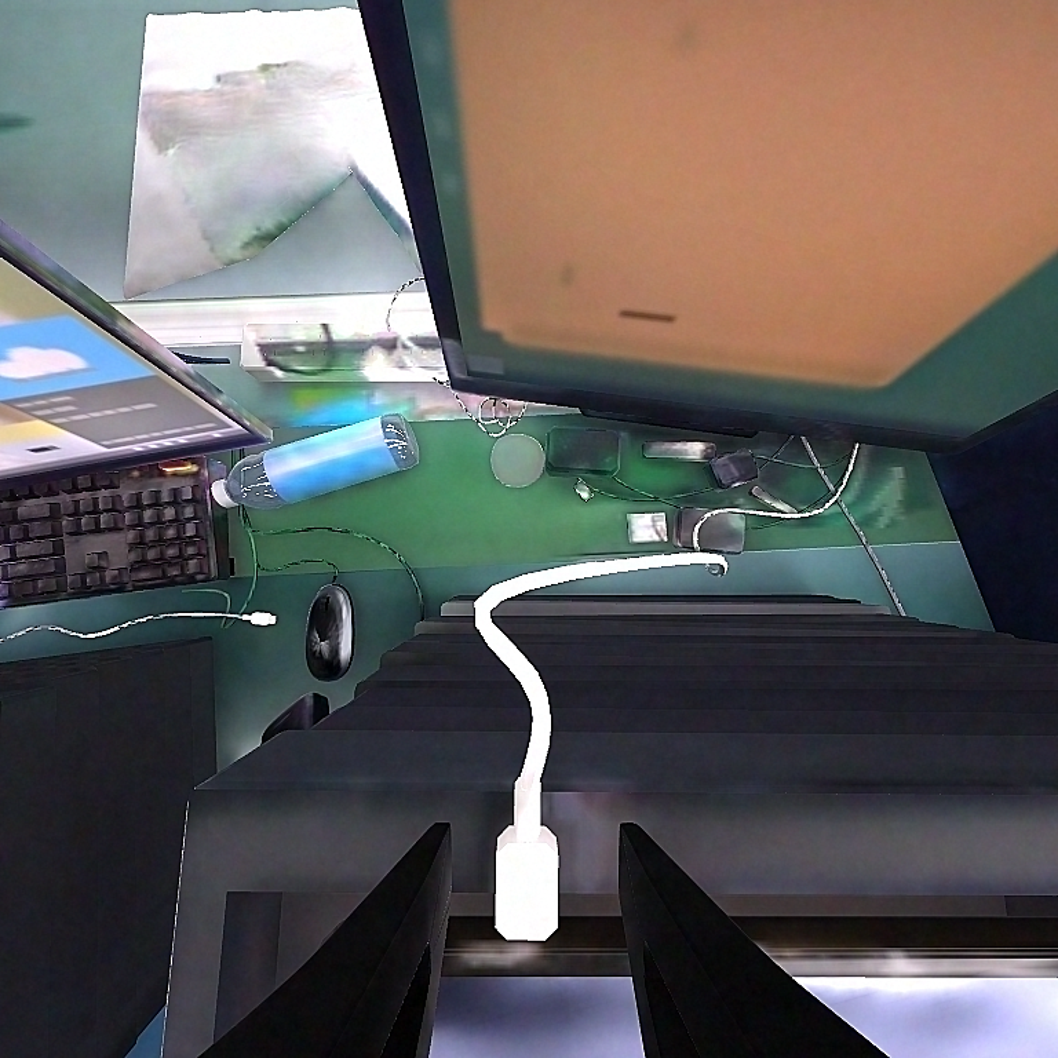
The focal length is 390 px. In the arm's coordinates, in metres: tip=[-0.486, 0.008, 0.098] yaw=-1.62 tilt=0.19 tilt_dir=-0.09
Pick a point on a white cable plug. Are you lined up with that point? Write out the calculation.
White cable plug: at (533, 842)
Going straight down, the gripper lands at: (533, 823)
Offset right in the image: about -0.001 m
Offset up in the image: about -0.003 m
Image right, in the arm's axes = (cos(yaw), sin(yaw)) = (cos(-1.62), sin(-1.62)) = (-0.049, -0.999)
Image up, in the arm's axes = (-sin(yaw), cos(yaw)) = (0.999, -0.049)
Move = offset right * image right + offset up * image up = -0.001 * (-0.049, -0.999) + (-0.003) * (0.999, -0.049) = (-0.003, 0.001) m
Goal = tip + move = (-0.486, 0.008) + (-0.003, 0.001) = (-0.489, 0.009) m
Distance to move = sqrt((-0.003)^2 + 0.001^2) = 0.003 m
Lined up (within 0.02 m)? 0.003 < 0.02, so yes
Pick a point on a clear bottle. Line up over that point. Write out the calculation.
Clear bottle: at (353, 452)
Going straight down, the gripper lands at: (533, 823)
Offset right in the image: about -0.182 m
Offset up in the image: about 0.174 m
Image right, in the arm's axes = (cos(yaw), sin(yaw)) = (cos(-1.62), sin(-1.62)) = (-0.049, -0.999)
Image up, in the arm's axes = (-sin(yaw), cos(yaw)) = (0.999, -0.049)
Move = offset right * image right + offset up * image up = -0.182 * (-0.049, -0.999) + 0.174 * (0.999, -0.049) = (0.183, 0.173) m
Goal = tip + move = (-0.486, 0.008) + (0.183, 0.173) = (-0.303, 0.181) m
Distance to move = sqrt(0.183^2 + 0.173^2) = 0.252 m
Lined up before moving (within 0.02 m)? 0.252 >= 0.02, so no
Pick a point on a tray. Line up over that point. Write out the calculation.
Tray: at (856, 697)
Going straight down, the gripper lands at: (533, 823)
Offset right in the image: about 0.137 m
Offset up in the image: about -0.001 m
Image right, in the arm's axes = (cos(yaw), sin(yaw)) = (cos(-1.62), sin(-1.62)) = (-0.049, -0.999)
Image up, in the arm's axes = (-sin(yaw), cos(yaw)) = (0.999, -0.049)
Move = offset right * image right + offset up * image up = 0.137 * (-0.049, -0.999) + (-0.001) * (0.999, -0.049) = (-0.008, -0.137) m
Goal = tip + move = (-0.486, 0.008) + (-0.008, -0.137) = (-0.494, -0.129) m
Distance to move = sqrt((-0.008)^2 + (-0.137)^2) = 0.137 m
Lined up before moving (within 0.02 m)? 0.137 >= 0.02, so no
